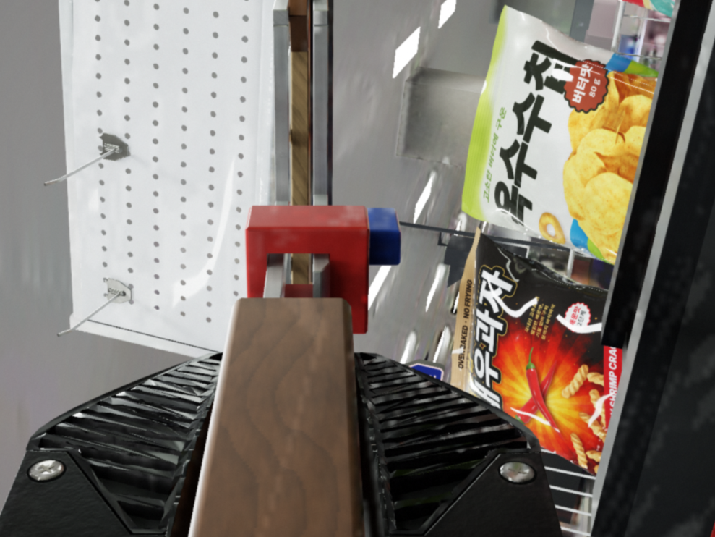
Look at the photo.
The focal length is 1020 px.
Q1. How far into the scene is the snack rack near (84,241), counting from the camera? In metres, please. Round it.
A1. About 0.90 m from the camera.

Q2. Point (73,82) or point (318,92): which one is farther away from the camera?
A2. Point (73,82).

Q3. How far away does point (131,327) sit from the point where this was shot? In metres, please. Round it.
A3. Depth: 0.93 m.

